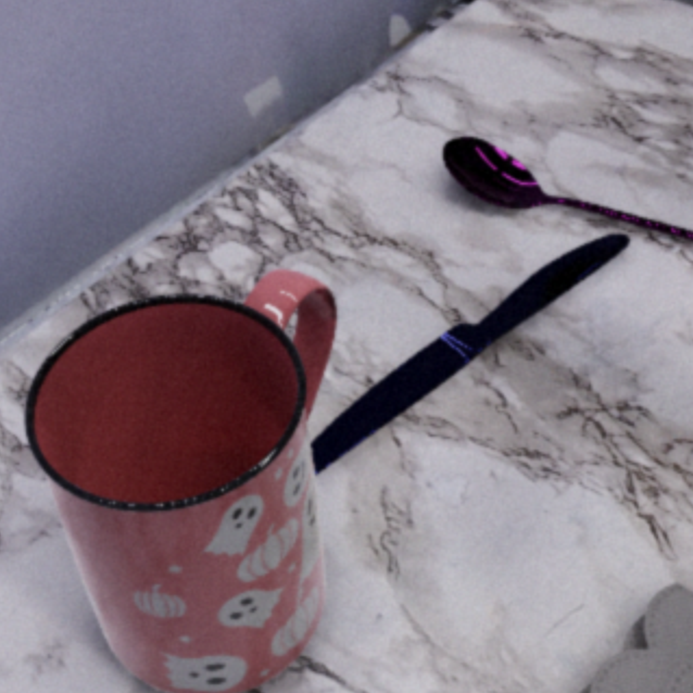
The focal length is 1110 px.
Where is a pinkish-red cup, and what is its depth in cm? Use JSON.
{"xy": [209, 509], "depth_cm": 31.8}
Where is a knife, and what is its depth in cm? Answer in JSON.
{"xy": [396, 398], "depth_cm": 48.3}
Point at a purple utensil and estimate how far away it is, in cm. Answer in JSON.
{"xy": [489, 179], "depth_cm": 57.9}
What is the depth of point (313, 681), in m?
0.40
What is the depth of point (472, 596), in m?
0.41
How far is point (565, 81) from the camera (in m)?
0.64
